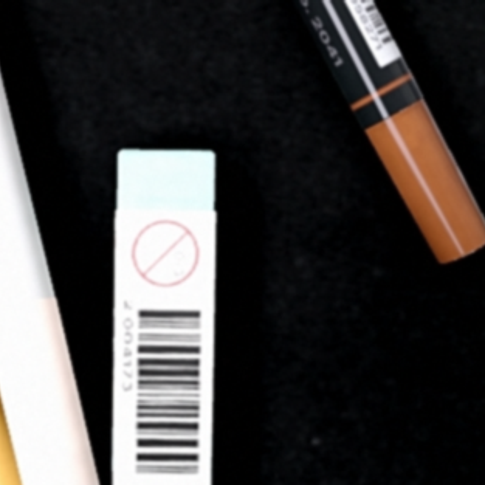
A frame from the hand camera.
Q: Could you estimate how far the brown cylinder at (428,189) is from the camera?
[A] 0.172 meters
[B] 0.365 meters
A: A
Q: What is the true length of the brown cylinder at (428,189), not its size in pixels?
[A] 0.035 meters
[B] 0.025 meters
[C] 0.074 meters
[D] 0.051 meters
A: B
